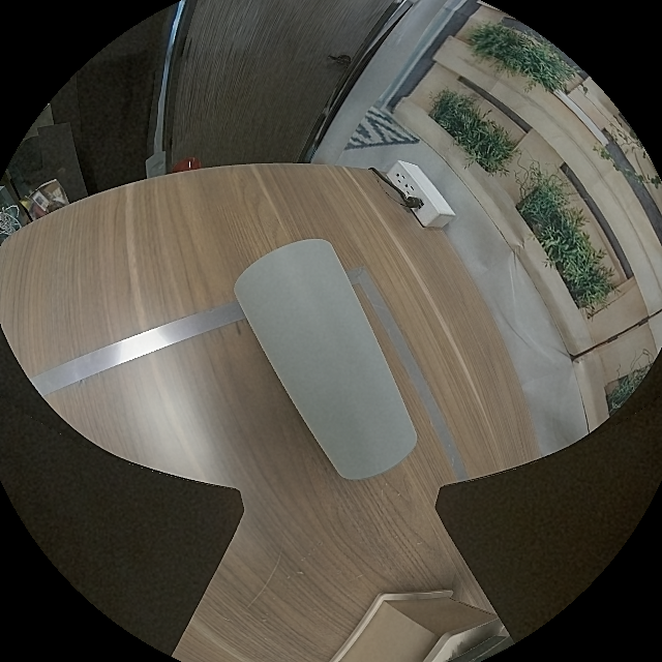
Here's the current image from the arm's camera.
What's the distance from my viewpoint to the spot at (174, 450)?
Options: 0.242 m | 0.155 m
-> 0.155 m
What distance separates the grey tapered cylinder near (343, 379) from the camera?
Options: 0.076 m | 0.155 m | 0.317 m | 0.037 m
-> 0.155 m
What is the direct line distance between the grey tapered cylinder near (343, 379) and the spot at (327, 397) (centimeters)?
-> 1.6 cm
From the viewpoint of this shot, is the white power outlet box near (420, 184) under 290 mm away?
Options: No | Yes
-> No
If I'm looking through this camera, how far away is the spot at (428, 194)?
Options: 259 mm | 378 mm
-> 378 mm
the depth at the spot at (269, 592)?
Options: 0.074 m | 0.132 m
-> 0.132 m
